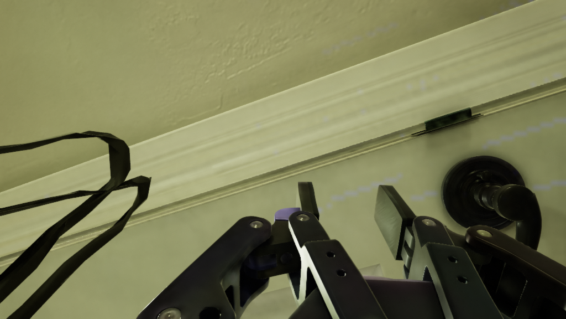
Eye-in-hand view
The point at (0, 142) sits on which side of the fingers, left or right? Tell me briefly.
Should be left.
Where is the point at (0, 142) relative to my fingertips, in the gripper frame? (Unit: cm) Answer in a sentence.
The gripper should go 34.1 centimeters left, 1.5 centimeters down and 16.6 centimeters forward.
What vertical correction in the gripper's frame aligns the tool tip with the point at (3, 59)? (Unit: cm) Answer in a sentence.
It's 7.0 centimeters up in the gripper's frame.
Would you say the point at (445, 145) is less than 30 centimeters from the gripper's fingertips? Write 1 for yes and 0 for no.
1
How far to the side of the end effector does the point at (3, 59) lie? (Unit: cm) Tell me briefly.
Maybe 33.5 centimeters left.
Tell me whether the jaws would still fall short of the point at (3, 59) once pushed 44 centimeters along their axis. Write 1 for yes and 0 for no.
0
